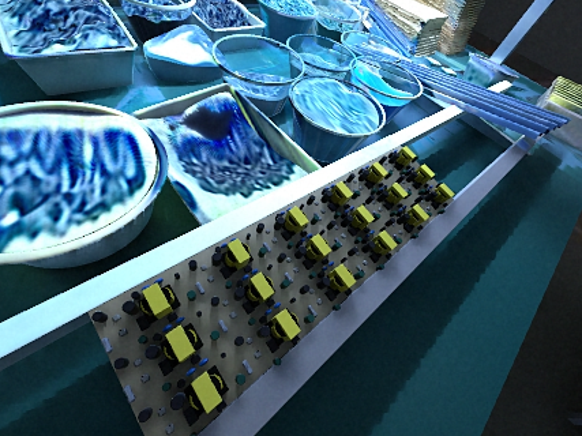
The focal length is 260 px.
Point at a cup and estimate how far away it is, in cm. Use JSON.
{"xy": [337, 106], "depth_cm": 40.0}
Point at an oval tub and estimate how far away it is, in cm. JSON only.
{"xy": [70, 164], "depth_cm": 26.1}
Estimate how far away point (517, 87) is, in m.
0.85
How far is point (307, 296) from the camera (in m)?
0.23
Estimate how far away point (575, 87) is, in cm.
72.7
